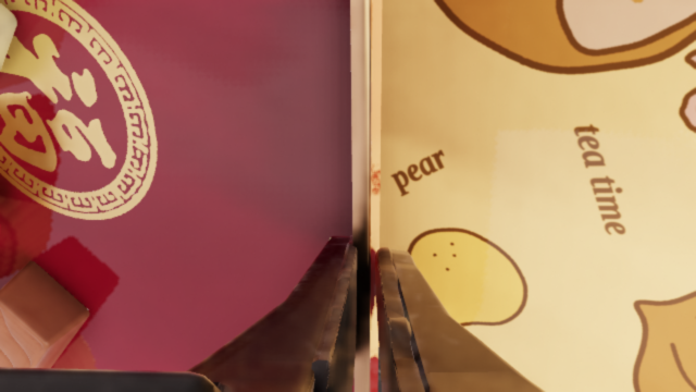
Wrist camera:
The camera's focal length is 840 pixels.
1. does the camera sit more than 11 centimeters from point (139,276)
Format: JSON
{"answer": true}
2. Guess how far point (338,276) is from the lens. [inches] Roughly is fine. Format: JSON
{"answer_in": 5}
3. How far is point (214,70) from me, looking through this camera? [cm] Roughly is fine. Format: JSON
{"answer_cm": 15}
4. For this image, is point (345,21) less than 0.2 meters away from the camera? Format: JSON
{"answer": true}
